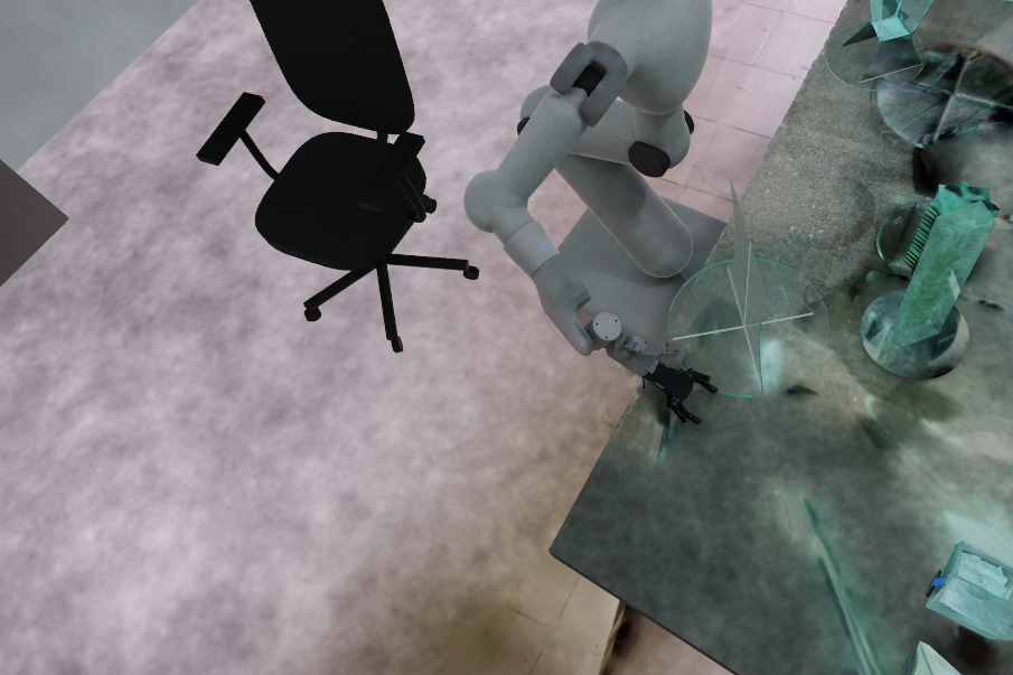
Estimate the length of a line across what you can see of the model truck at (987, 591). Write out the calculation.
Actual span ≈ 12.8 cm
Edge pixels: (969, 629), (1003, 560)
Span in the image = √((1003 - 969)² + (629 - 560)²) = 77 px
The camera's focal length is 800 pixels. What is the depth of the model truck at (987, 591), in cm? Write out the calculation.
Depth = focal length × actual span / span in the image = 800 × 12.8 / 77 = 133.0 cm
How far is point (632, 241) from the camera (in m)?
2.240
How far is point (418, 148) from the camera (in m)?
2.244
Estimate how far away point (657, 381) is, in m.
1.583
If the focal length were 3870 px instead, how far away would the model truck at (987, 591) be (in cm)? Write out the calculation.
Depth = focal length × actual span / span in the image = 3870 × 12.8 / 77 = 643.3 cm
